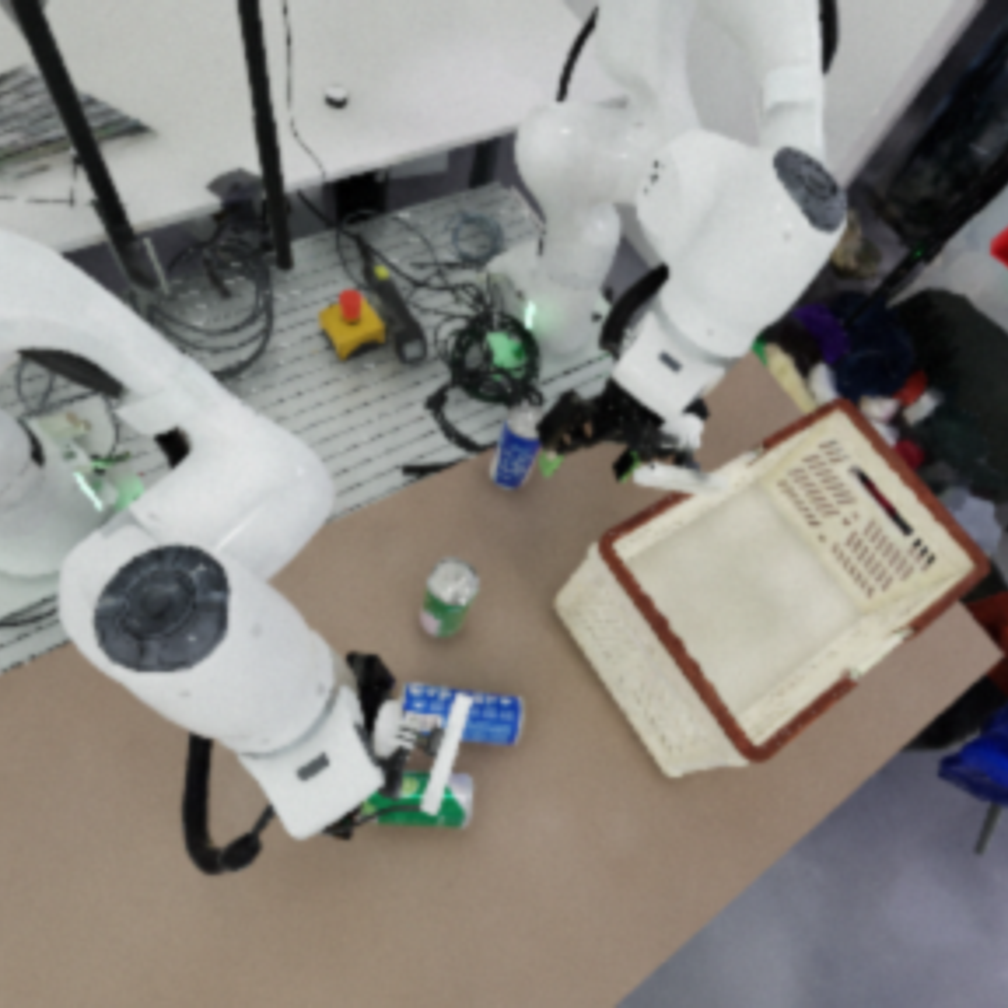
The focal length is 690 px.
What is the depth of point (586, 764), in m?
0.793
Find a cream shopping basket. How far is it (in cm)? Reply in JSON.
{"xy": [687, 670], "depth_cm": 64.2}
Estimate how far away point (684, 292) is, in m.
0.536
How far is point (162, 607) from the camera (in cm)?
34.9
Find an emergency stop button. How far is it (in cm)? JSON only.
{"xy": [365, 330], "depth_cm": 107.9}
